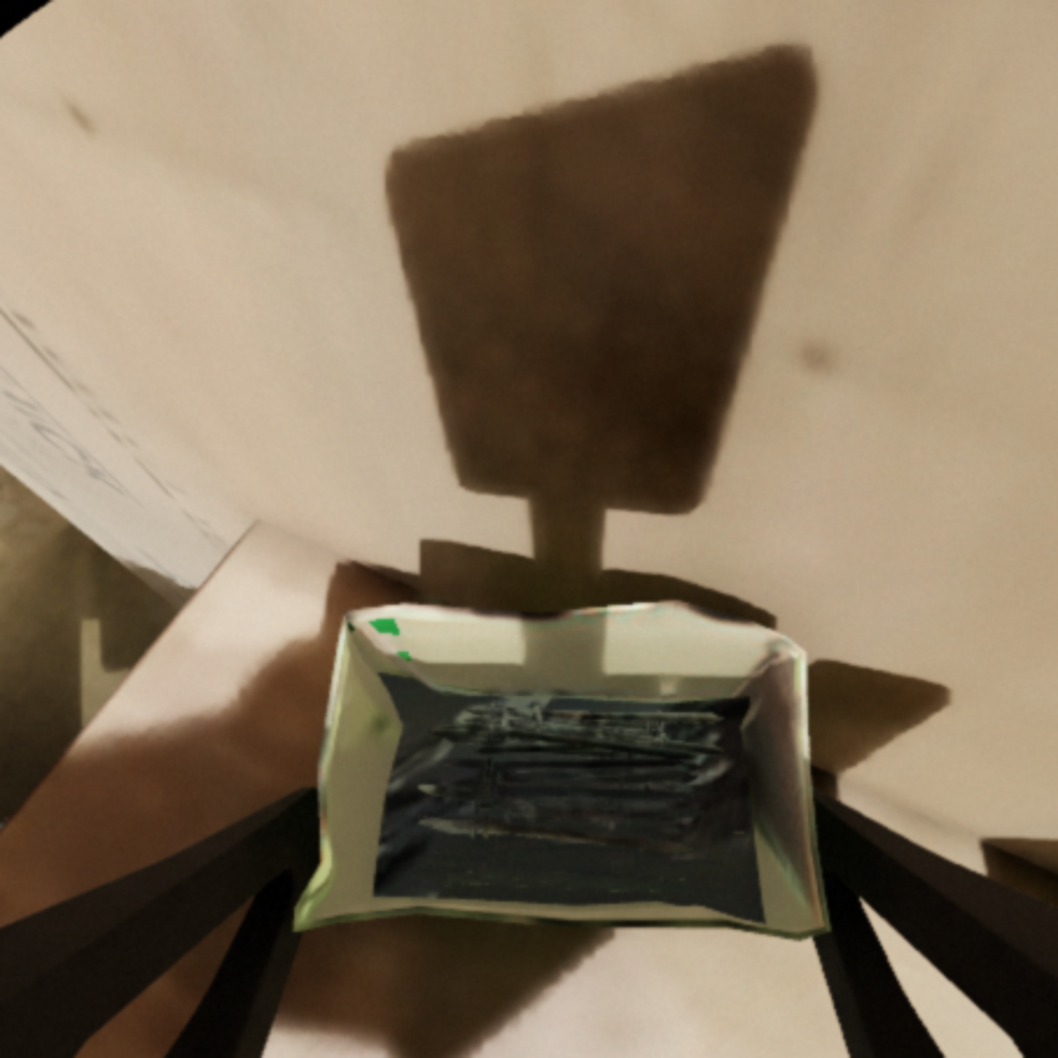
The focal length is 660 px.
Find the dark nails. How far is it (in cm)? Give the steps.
Position in the image: (414, 778)
Edge pixels: (385, 795), (749, 795)
Span in the image = 749 - 385 = 364 px
Actual span: about 7.2 cm
Distance = focal length * actual span / span in the image = 660 * 7.2 / 364 = 13.1 cm
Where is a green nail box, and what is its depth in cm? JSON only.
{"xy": [358, 750], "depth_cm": 11.5}
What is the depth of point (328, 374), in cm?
12.1
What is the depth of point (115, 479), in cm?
25.1
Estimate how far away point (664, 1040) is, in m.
0.147
